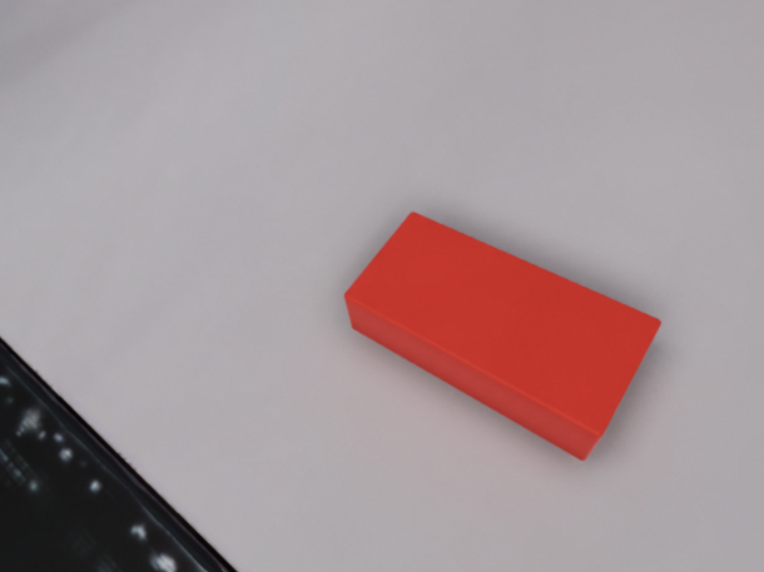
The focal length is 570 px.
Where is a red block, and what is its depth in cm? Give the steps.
Position in the image: (546, 359)
Endpoints: (372, 259), (624, 392)
Span in the image = √((624 − 372)² + (392 − 259)²) = 285 px
Actual span ≈ 4.9 cm
Depth = focal length × actual span ÷ span in the image = 570 × 4.9 ÷ 285 = 9.8 cm
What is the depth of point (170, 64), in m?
0.187
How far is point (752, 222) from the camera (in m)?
0.120
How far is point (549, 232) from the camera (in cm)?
12.7
